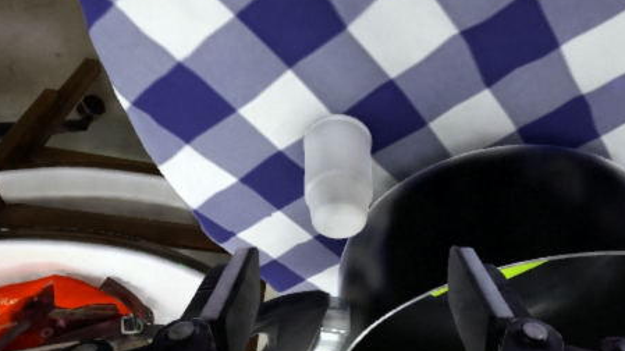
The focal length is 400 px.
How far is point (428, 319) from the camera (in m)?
0.385
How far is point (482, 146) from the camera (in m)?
0.270
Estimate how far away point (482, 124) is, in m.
0.258
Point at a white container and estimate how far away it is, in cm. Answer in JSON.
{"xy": [344, 194], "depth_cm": 20.4}
